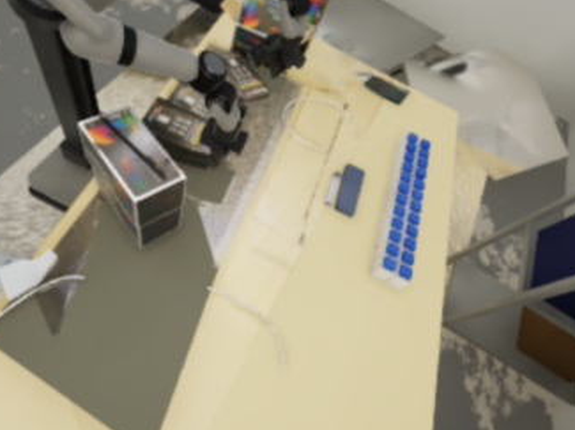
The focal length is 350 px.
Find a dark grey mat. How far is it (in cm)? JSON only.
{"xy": [87, 344], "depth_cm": 65.9}
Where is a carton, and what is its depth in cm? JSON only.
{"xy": [138, 186], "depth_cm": 60.0}
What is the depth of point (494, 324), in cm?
171.0
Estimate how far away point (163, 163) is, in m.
0.632
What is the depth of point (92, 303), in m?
0.692
